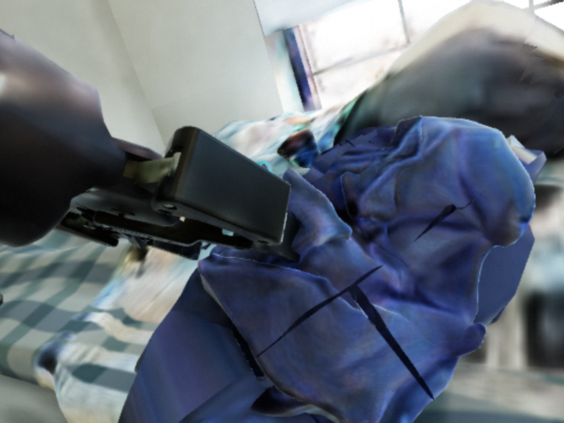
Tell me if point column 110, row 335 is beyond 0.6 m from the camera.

no

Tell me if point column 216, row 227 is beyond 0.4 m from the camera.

no

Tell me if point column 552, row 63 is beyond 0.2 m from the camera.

yes

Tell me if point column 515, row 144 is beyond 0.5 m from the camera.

no

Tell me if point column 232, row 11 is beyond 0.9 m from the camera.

yes

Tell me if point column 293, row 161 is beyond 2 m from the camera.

no

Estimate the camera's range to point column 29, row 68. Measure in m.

0.142

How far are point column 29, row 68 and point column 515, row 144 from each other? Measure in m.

0.255

